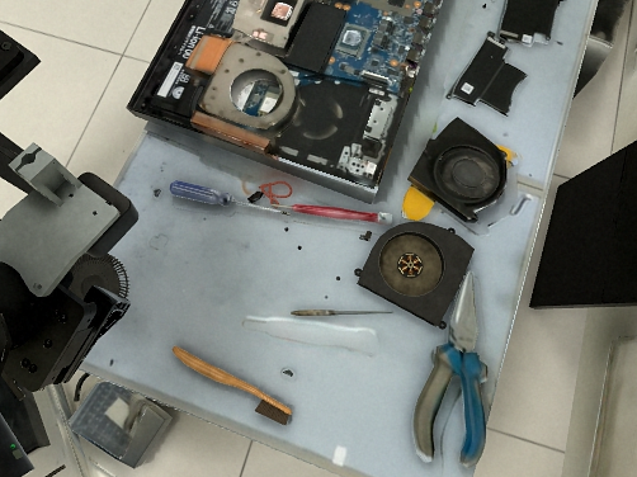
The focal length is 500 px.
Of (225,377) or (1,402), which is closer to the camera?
(225,377)

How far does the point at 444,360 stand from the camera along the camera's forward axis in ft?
1.442

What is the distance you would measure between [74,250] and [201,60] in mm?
265

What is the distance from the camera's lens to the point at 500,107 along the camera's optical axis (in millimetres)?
514

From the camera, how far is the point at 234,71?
491mm

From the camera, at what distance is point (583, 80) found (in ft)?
2.346

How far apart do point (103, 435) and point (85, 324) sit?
0.405 m

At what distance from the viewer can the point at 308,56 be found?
19.61 inches

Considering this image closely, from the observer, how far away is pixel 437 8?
1.662ft

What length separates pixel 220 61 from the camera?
1.622 feet

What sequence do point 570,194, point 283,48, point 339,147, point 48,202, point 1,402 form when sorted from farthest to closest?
point 570,194
point 1,402
point 283,48
point 339,147
point 48,202

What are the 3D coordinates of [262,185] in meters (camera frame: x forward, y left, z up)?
(0.494, 0.056, 0.053)

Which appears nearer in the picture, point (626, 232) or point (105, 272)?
point (105, 272)

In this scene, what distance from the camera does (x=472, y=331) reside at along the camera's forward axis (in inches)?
17.67

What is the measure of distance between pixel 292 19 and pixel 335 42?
1.95 inches

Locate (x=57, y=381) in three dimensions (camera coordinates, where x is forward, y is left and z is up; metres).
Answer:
(0.342, 0.173, -0.095)

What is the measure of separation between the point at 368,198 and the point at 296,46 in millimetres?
176
